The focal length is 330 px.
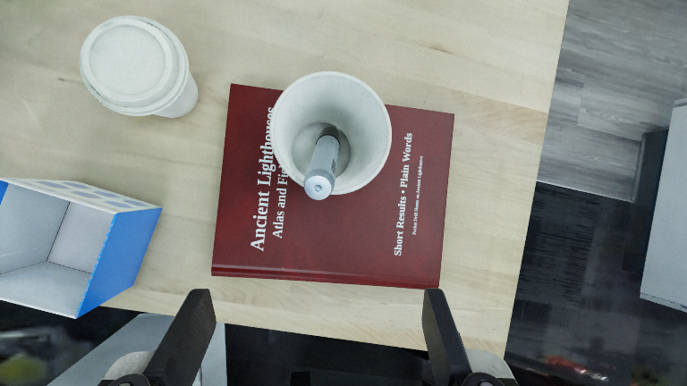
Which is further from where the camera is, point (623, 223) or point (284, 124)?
point (623, 223)

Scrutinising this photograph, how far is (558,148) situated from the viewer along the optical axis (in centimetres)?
139.2

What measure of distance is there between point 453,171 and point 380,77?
0.474 feet

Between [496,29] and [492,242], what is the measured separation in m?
0.27

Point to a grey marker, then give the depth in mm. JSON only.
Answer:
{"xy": [320, 187], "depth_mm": 208}

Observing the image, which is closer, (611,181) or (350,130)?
(350,130)

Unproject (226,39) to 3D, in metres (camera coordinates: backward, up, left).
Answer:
(-0.365, 0.172, 0.131)

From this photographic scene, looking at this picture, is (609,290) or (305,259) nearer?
(305,259)

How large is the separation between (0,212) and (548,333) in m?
1.72

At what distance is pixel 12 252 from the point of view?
0.955 feet

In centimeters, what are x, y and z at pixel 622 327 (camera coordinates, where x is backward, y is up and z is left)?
(-143.8, -59.5, -123.1)

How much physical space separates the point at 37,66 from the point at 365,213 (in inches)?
14.78

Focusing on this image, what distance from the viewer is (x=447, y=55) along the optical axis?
40.1 centimetres

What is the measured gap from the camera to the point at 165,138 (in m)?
0.36

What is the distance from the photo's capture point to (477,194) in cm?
40.7

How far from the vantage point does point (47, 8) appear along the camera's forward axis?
1.116 ft

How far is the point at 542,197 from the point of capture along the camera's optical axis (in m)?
1.38

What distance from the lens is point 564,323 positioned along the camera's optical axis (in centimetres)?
139.9
